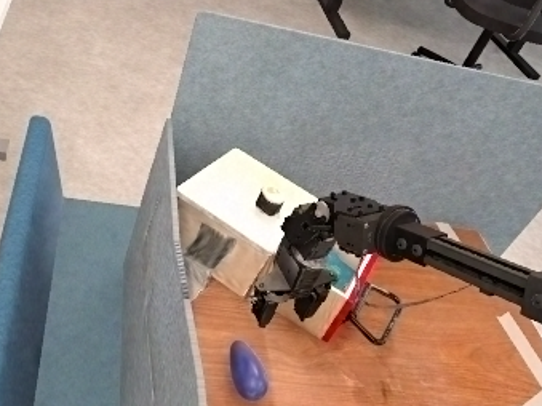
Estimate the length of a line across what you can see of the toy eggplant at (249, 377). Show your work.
Real size ≈ 7.4 cm
Opposite edges: (237, 340), (257, 400)
Size in pixels = √((257 − 237)² + (400 − 340)²) = 63 px
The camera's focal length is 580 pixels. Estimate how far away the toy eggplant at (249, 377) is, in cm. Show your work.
Depth = focal length × real size ÷ size in pixels = 580 × 7.4 ÷ 63 = 68.1 cm
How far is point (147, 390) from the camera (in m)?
0.667
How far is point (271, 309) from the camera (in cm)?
60.1
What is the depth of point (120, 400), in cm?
82.0
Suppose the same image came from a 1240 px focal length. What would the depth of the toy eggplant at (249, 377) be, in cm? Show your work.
Depth = focal length × real size ÷ size in pixels = 1240 × 7.4 ÷ 63 = 145.7 cm
